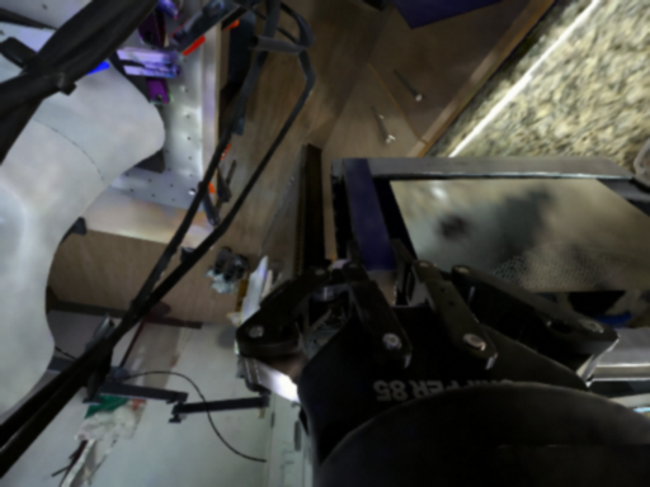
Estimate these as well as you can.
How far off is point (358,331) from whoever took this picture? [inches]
3.3
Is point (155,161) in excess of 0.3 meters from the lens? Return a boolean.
True
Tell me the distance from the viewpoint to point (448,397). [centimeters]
3.9
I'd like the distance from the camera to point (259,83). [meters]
0.992
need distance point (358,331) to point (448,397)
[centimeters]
4.7
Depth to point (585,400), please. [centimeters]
3.6
